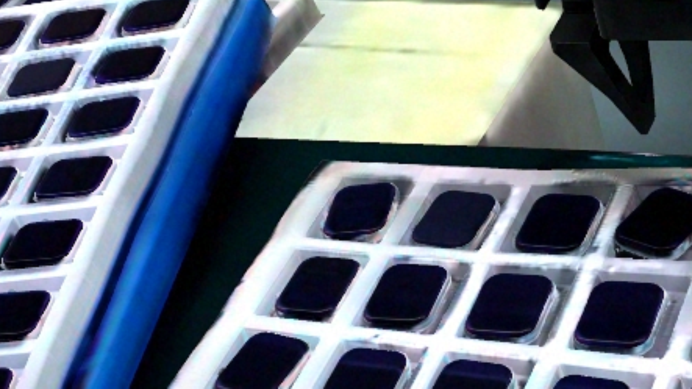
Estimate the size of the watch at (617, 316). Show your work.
True size ≈ 3.7 cm
Edges: (582, 313), (661, 321)
Apparent size = sqrt((661 - 582)^2 + (321 - 313)^2) = 79 px
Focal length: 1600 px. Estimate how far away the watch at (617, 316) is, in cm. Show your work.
Depth = focal length * true size / apparent size = 1600 * 3.7 / 79 = 74.9 cm
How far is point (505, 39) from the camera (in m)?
1.53
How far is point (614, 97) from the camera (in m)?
0.72
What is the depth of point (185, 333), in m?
0.91
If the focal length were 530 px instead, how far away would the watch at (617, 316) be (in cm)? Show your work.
Depth = focal length * true size / apparent size = 530 * 3.7 / 79 = 24.8 cm
